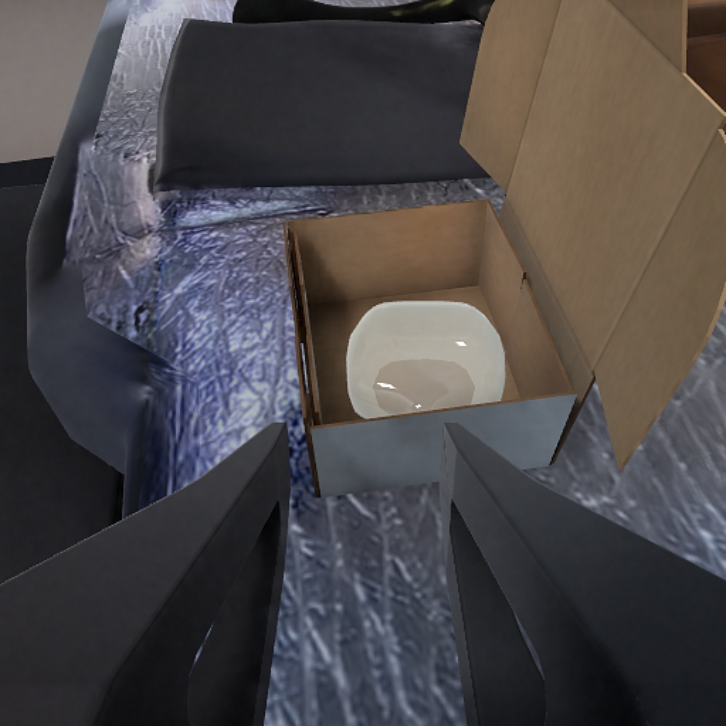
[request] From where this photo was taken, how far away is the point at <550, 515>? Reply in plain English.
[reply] It's about 7.2cm away.
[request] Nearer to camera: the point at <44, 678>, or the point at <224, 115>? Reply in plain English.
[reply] The point at <44, 678>, I think.
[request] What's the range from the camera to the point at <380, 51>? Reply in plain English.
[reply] About 29.5cm from the camera.
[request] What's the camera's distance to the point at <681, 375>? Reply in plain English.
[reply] Approximately 10.0cm.
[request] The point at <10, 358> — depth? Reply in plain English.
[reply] About 37.8cm.
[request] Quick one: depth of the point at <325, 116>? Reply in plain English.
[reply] The depth is 26.0cm.
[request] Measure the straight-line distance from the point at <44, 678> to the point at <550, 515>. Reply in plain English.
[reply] Roughly 5.0cm in a straight line.
